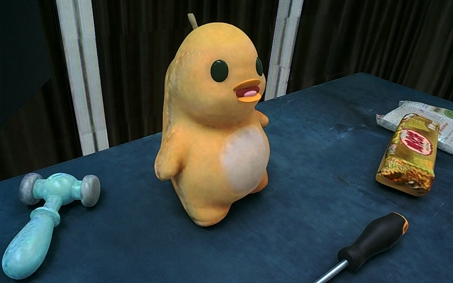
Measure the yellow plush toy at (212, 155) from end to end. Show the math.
Actual size ≈ 19.8 cm
Edges: (204, 226), (229, 24)
Apparent size = √((229 - 204)² + (226 - 24)²) = 204 px
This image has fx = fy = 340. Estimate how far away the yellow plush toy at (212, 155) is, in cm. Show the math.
Depth = focal length · actual size / apparent size = 340 · 19.8 / 204 = 33.0 cm
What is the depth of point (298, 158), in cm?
49.5
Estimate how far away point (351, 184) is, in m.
0.450
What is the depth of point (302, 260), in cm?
33.4
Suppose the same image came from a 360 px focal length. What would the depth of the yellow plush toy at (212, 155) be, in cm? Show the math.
Depth = focal length · actual size / apparent size = 360 · 19.8 / 204 = 34.9 cm
